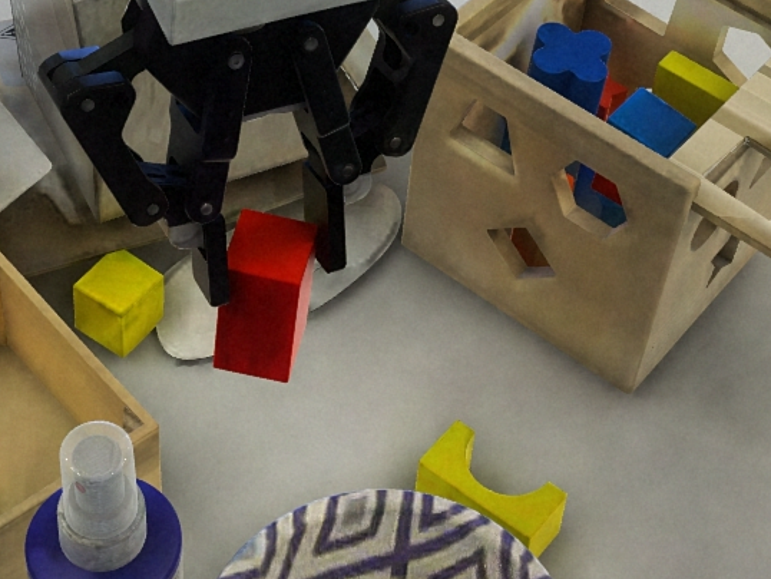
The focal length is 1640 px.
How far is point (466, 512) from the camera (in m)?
0.674
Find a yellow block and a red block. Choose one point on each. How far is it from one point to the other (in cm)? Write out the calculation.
Yellow block: at (128, 293), depth: about 74.3 cm
Red block: at (264, 264), depth: about 57.1 cm
Difference in the image plane: about 8.3 cm
Depth difference = 74.3 - 57.1 = 17.2 cm
Straight-line distance = sqrt(difference in the image plane^2 + depth difference^2) = sqrt(8.3^2 + 17.2^2) = 19.1 cm
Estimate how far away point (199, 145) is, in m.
0.530
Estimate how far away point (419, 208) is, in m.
0.794
